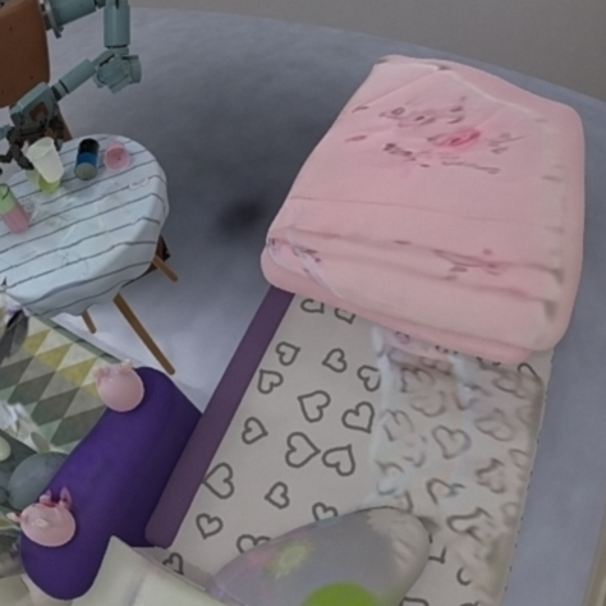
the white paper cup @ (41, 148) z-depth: 0.90 meters.
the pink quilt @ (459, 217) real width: 0.89 meters.
